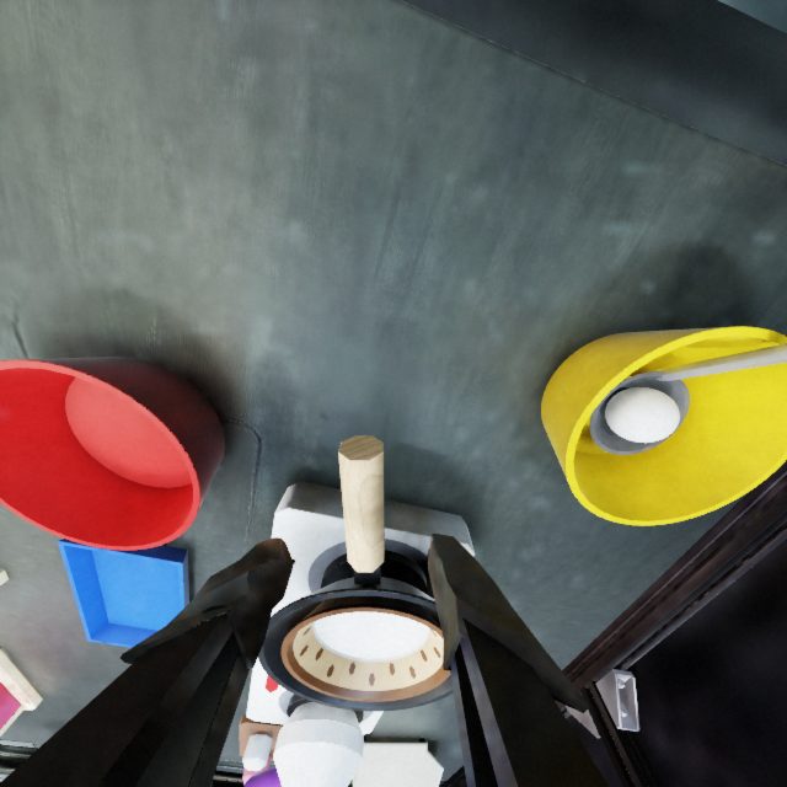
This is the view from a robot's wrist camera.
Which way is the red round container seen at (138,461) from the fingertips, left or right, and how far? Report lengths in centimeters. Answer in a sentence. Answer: Lining my fingers up with the red round container seen at (138,461) takes a sideways move of 15.2 centimeters left.
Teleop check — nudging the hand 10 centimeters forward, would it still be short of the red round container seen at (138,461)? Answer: no
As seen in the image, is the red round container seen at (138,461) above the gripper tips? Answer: Yes.
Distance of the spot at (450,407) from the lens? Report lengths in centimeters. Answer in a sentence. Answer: Measured from the camera, the spot at (450,407) is 16.3 centimeters away.
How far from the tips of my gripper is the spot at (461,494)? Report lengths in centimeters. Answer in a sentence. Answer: The straight-line distance between the gripper tips and the spot at (461,494) is 11.7 centimeters.
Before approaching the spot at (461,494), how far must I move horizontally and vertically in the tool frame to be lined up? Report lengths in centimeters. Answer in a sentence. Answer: It's 5.8 centimeters right and 5.4 centimeters down in the gripper's frame.
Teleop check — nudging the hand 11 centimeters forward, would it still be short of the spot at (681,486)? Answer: no
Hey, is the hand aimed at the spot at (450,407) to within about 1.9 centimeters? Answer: no
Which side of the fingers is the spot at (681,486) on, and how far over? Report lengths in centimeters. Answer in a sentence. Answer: To line the gripper up with the spot at (681,486), it needs to move 16.0 centimeters right.
